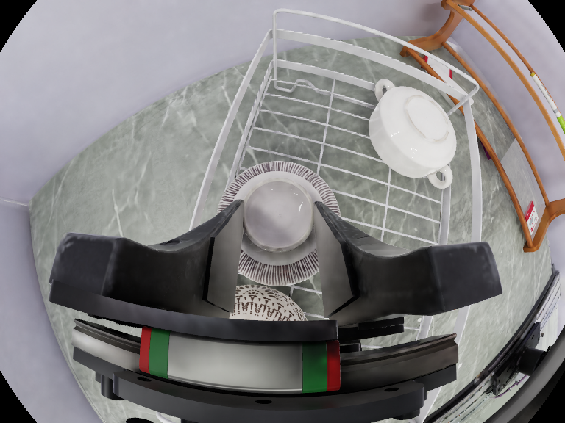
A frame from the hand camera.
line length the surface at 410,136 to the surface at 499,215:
0.305 m
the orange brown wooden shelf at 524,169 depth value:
0.277 m
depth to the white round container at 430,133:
0.189 m
